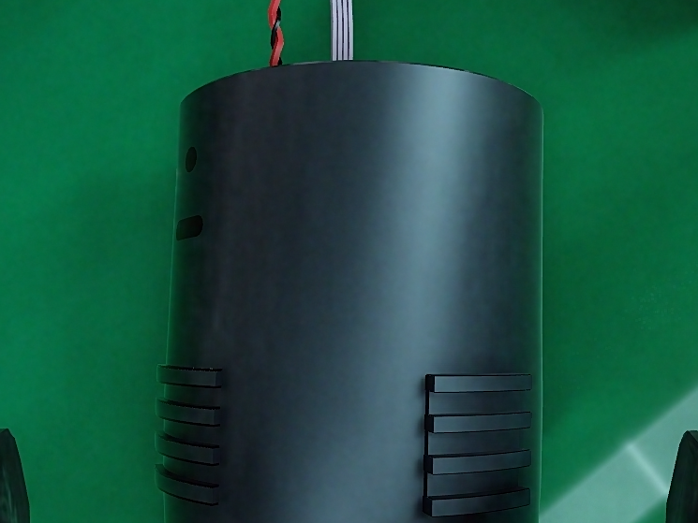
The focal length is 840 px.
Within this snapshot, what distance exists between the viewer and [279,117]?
0.10 metres

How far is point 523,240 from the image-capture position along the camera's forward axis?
0.11 m

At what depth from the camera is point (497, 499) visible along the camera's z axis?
0.10 m

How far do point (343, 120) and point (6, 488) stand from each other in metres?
0.06

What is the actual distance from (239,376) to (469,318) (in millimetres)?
29

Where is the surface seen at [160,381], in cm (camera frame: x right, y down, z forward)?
(-2.6, 1.6, 11.5)

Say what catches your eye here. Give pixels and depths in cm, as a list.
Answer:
- dark housing (405, 269): 10.2 cm

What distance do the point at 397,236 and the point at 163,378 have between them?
38 mm

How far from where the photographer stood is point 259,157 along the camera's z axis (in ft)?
0.34

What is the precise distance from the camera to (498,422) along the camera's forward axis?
4.02 inches

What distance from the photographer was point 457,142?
105 millimetres

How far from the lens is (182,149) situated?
0.12 metres

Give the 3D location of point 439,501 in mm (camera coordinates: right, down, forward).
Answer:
(11, 28, 97)

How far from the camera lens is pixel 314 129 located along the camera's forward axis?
0.10 metres

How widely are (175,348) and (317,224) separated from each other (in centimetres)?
2.8
